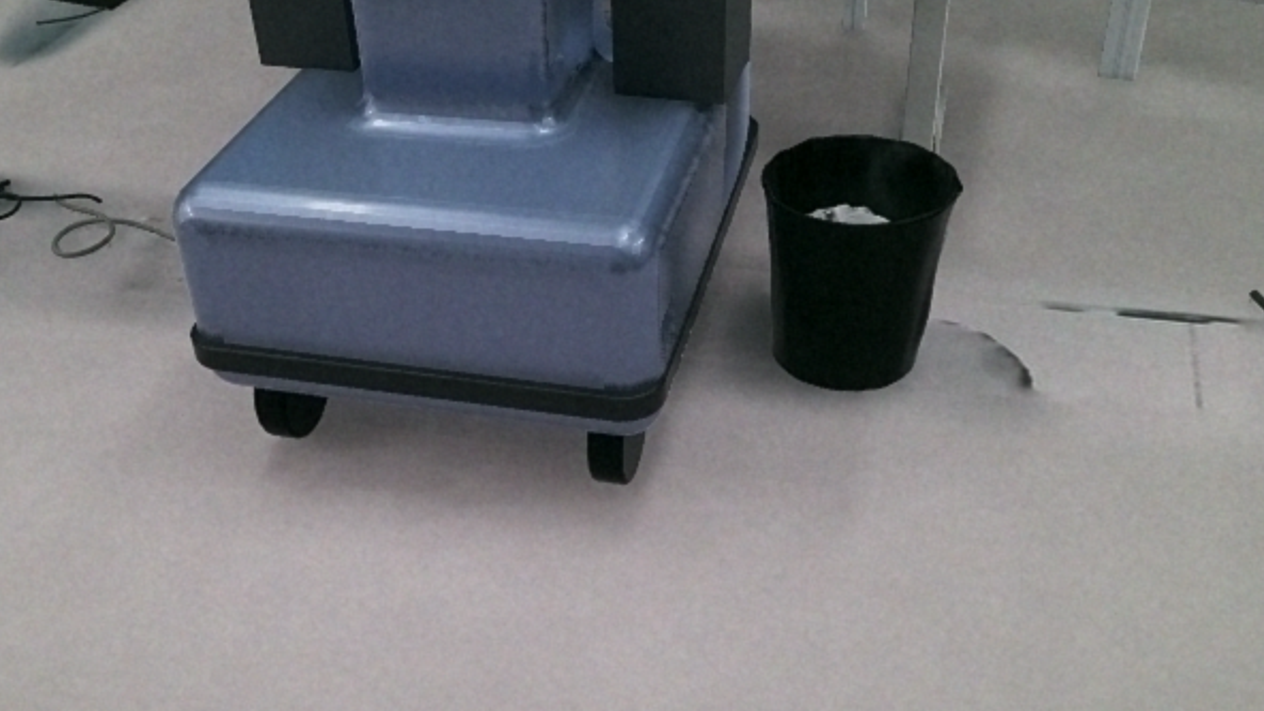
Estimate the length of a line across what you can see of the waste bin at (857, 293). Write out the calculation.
True span ~ 34.9 cm
Opposite edges: (861, 134), (861, 390)
Span in the image = 390 - 134 = 256 px
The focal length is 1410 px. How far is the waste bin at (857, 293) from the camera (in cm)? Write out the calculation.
Depth = focal length * true span / span in the image = 1410 * 34.9 / 256 = 192.2 cm
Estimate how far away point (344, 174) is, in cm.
163.1
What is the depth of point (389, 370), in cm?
164.7
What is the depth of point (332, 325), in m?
1.65
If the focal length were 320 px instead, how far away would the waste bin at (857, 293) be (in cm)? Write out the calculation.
Depth = focal length * true span / span in the image = 320 * 34.9 / 256 = 43.6 cm
